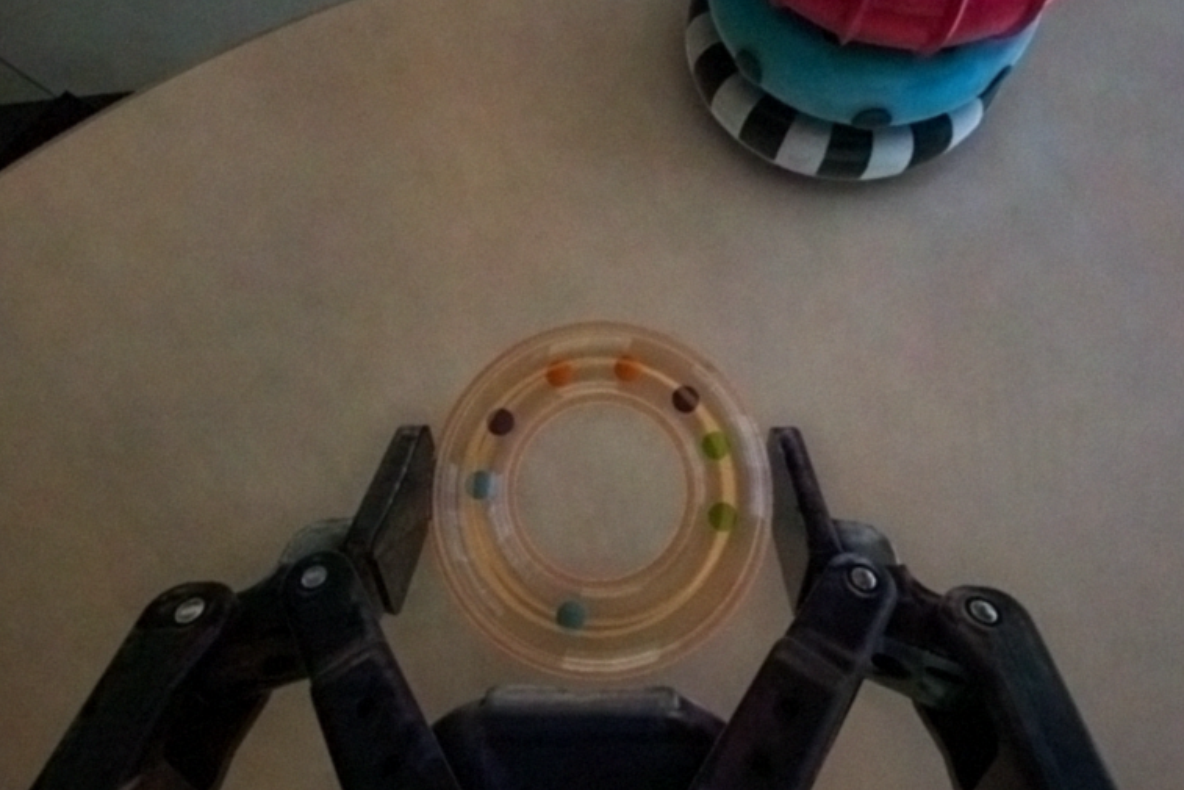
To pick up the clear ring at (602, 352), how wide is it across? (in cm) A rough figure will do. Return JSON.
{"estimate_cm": 8}
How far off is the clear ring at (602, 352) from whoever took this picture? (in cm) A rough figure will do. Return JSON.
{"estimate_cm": 14}
